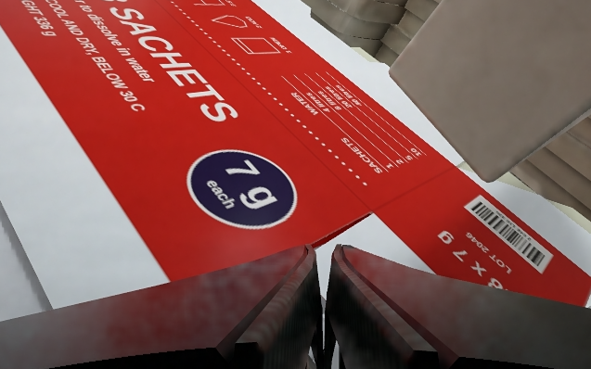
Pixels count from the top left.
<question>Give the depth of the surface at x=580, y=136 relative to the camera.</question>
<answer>roughly 37.6 cm</answer>
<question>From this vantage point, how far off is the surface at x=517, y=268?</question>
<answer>roughly 17.4 cm</answer>
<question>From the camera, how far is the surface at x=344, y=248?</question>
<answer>roughly 6.8 cm</answer>
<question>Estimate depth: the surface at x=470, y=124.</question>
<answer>roughly 6.6 cm</answer>
